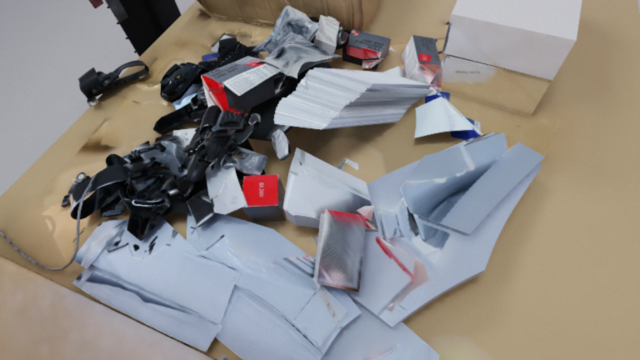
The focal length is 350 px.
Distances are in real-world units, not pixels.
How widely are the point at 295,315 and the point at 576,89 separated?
67.2 cm

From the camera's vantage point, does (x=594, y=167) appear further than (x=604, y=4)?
No

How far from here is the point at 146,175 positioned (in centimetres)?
62.6

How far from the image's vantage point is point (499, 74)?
62.8 cm

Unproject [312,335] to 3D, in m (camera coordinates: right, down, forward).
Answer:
(-0.010, 0.194, 0.441)

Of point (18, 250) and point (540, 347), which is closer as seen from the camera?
point (540, 347)

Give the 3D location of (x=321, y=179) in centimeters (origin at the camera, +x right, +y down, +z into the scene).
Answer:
(0.2, -0.1, 52.1)

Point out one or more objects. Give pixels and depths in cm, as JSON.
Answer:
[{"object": "strap mount", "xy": [157, 203], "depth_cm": 55.1}, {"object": "box", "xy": [502, 84], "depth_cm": 64.0}, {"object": "grey red carton", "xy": [426, 67], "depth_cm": 68.3}]

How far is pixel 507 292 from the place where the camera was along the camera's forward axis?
1.607 ft

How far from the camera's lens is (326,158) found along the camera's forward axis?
64.2cm

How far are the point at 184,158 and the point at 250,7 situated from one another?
0.47m

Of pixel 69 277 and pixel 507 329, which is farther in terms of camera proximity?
pixel 69 277

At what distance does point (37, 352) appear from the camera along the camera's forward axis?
6.6 cm

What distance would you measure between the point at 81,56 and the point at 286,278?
234.4cm

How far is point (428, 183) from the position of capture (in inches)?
20.84

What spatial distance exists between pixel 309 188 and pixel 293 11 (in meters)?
0.38

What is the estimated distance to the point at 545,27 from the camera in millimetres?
542

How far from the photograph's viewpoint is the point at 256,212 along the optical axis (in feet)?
1.71
